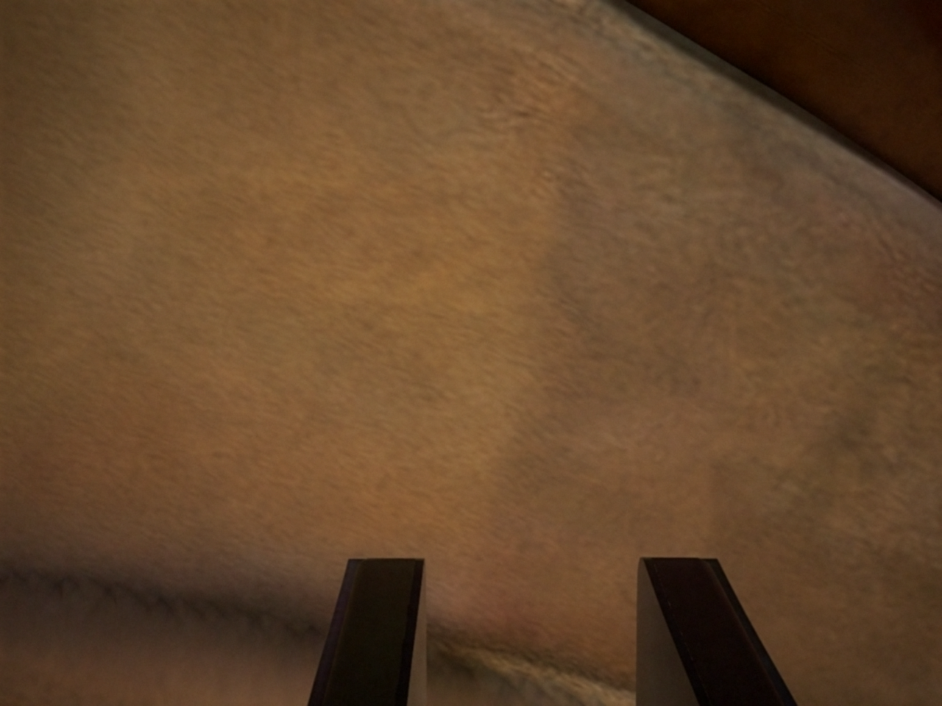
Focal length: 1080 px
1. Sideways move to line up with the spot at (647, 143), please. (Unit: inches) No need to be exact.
Right: 1 in.
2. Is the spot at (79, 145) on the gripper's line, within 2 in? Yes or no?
No.
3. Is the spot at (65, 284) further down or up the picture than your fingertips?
Up.
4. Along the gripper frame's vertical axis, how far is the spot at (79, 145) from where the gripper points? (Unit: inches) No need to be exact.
Up: 2 in.
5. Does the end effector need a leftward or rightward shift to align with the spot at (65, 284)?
Left.
